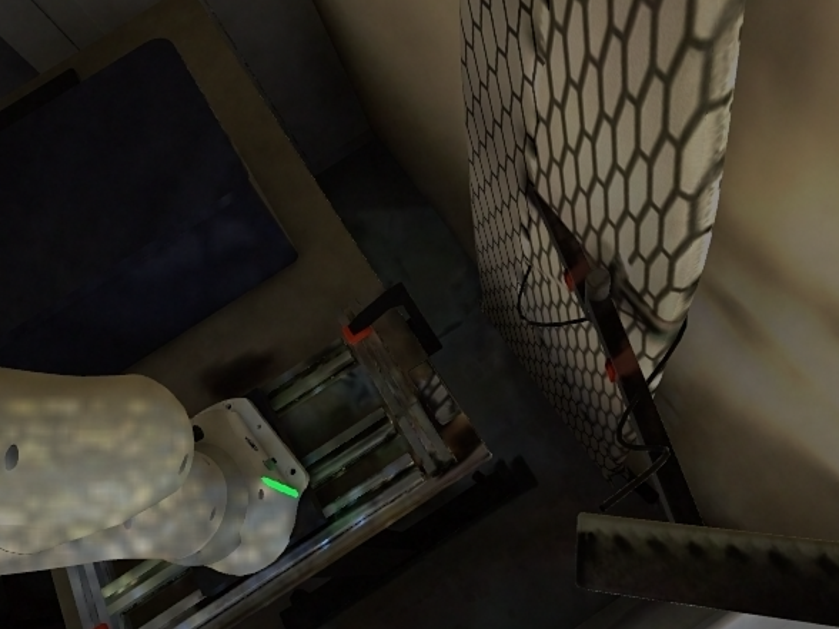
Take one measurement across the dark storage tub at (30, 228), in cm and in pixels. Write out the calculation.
Actual size ~ 37.5 cm
Opposite edges: (12, 124), (152, 352)
Size in the image = sqrt((152 - 12)**2 + (352 - 124)**2) = 268 px
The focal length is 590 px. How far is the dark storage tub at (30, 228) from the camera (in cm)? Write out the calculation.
Depth = focal length * actual size / size in the image = 590 * 37.5 / 268 = 82.6 cm
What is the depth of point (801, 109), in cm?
33.9
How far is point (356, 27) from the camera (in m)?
1.275
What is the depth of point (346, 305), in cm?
89.5
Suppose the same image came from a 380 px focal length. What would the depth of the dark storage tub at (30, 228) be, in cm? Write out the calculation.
Depth = focal length * actual size / size in the image = 380 * 37.5 / 268 = 53.2 cm
